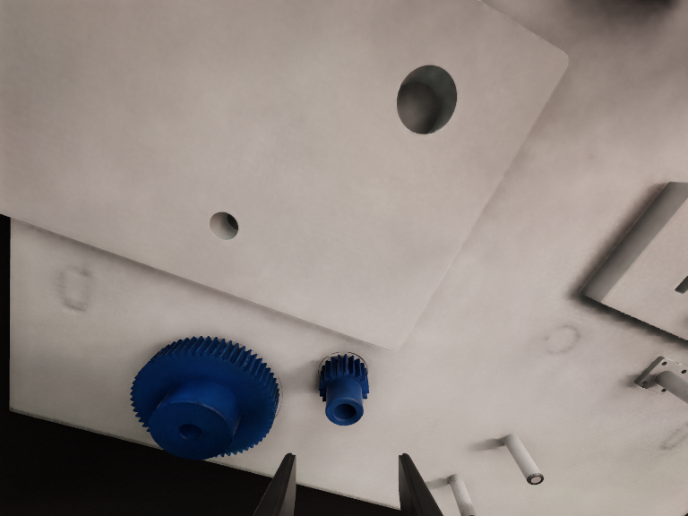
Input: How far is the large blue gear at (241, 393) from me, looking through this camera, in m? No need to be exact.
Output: 0.11 m
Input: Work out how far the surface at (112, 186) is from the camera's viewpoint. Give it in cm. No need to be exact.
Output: 8 cm
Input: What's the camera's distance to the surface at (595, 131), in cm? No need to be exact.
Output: 9 cm
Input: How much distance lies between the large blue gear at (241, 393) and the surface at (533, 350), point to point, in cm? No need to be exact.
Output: 13 cm
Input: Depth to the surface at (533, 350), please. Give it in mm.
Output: 118 mm
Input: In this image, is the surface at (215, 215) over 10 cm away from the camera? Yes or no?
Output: No
